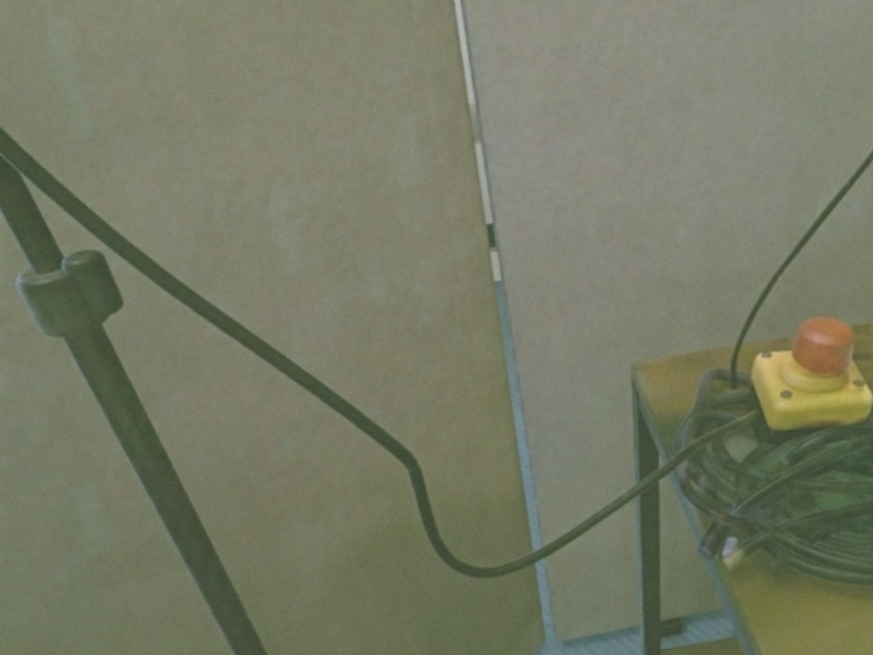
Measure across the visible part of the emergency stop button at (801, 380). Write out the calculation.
Physical size ~ 8.5 cm
Endpoints: (748, 394), (856, 366)
Size in the image = sqrt((856 - 748)**2 + (394 - 366)**2) = 112 px
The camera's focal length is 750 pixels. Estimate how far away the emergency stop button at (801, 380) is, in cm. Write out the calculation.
Distance from the camera = focal length * physical size / size in the image = 750 * 8.5 / 112 = 56.9 cm
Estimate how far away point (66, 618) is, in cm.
58.8
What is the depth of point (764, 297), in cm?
58.4
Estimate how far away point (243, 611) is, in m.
0.371
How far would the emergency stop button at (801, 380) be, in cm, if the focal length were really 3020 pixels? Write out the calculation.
Distance from the camera = focal length * physical size / size in the image = 3020 * 8.5 / 112 = 229.2 cm
